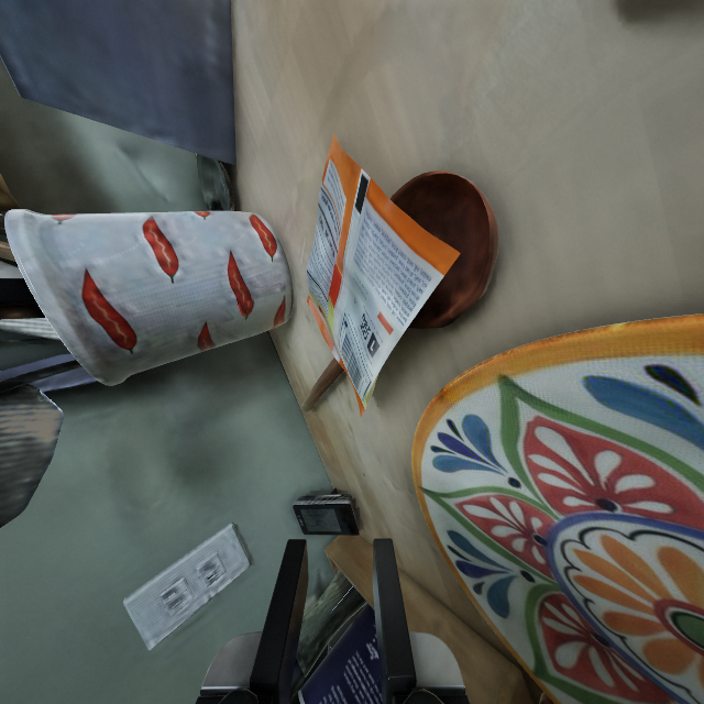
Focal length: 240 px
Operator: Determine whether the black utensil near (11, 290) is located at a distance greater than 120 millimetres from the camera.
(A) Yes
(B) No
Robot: A
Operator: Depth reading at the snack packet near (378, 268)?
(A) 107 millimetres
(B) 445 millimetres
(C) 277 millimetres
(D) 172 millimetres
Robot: A
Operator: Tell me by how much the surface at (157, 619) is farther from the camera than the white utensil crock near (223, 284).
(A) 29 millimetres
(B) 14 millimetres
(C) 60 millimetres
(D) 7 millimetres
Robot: C
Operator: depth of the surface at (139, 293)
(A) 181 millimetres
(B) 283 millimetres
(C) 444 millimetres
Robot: A
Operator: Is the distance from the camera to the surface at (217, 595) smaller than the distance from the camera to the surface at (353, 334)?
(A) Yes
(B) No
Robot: B
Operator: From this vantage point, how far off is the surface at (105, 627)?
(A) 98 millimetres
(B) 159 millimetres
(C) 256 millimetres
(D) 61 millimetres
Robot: C
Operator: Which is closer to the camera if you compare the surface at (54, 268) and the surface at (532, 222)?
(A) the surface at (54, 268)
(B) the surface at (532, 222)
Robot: B
